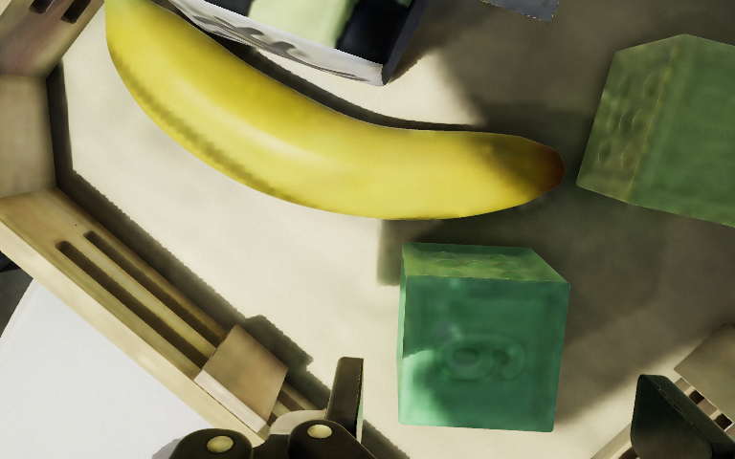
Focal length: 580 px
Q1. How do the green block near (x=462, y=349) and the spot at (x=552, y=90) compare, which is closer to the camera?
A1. green block near (x=462, y=349)

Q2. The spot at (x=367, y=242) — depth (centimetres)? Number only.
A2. 24.5

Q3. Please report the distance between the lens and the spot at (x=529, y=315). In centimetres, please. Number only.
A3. 19.5

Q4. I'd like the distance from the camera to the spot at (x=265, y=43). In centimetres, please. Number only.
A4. 17.9

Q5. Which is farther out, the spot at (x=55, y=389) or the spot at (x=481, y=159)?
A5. spot at (x=55, y=389)

